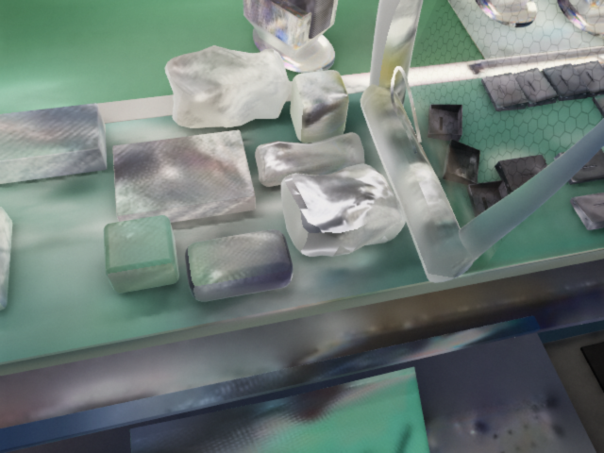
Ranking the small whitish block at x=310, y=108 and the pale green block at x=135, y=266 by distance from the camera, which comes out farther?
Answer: small whitish block
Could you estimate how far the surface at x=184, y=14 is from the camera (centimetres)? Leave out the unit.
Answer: 102.0
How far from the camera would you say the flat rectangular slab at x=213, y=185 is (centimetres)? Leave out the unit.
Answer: 75.1
